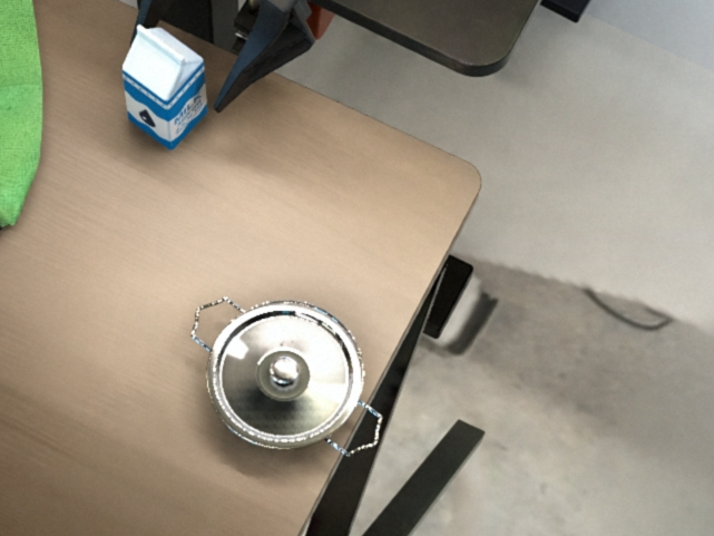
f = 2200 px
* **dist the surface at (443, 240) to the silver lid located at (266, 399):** 17cm
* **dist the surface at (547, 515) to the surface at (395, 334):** 74cm
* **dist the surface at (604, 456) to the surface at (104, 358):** 85cm
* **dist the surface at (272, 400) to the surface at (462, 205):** 20cm
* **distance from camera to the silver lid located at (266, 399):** 139cm
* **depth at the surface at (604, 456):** 217cm
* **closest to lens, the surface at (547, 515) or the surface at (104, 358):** the surface at (104, 358)
